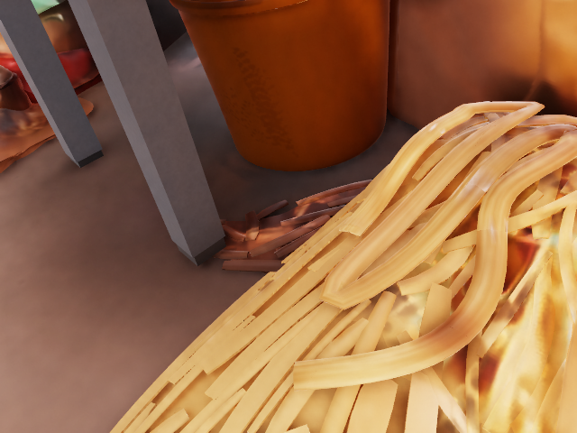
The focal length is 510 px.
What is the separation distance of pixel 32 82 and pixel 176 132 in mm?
331

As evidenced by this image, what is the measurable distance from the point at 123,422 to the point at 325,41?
15.37 inches

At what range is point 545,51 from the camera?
467 millimetres

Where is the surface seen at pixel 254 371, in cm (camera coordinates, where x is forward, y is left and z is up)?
(31.5, 2.1, -9.6)

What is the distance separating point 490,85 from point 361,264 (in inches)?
11.07

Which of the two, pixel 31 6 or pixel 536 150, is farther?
pixel 31 6

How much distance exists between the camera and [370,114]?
24.06 inches

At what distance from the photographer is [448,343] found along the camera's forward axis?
0.979ft

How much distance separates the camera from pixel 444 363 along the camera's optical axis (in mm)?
311

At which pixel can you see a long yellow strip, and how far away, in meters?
(438, 344), 0.299 meters

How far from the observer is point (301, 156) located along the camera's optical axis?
614 millimetres

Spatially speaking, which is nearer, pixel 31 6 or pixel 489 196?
pixel 489 196

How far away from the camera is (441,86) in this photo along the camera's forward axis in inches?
22.62

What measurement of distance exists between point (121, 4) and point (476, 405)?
35.8 centimetres

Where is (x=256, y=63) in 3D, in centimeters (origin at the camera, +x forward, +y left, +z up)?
(53.1, 3.4, 16.0)

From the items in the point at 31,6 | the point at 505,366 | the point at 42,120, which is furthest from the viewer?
the point at 42,120

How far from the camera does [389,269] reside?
0.342 meters

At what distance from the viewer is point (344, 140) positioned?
23.92 inches
